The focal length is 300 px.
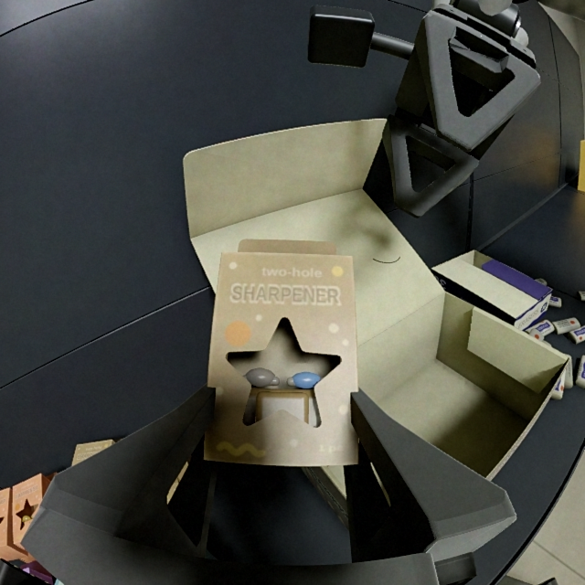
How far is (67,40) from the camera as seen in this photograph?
135 mm

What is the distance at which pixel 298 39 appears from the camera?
235mm

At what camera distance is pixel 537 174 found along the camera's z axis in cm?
67.7

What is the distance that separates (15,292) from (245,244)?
0.743 ft

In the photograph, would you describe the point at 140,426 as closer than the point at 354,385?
No

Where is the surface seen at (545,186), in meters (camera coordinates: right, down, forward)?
(0.879, -0.370, 0.754)

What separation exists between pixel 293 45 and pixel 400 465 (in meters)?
0.340

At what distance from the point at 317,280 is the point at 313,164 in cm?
18.8

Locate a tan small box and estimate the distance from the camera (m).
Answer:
[269,377], 0.101 m

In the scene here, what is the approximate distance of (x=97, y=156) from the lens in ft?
0.643

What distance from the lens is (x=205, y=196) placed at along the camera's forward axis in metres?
0.224

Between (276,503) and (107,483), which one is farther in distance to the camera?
(276,503)

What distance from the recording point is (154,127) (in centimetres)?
21.2

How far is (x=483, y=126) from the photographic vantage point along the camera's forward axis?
92 millimetres

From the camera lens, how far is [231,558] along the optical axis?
0.188 m

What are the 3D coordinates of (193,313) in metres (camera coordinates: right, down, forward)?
(-0.099, 0.021, 0.292)

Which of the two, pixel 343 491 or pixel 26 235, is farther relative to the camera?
pixel 26 235

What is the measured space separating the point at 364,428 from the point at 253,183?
0.706ft
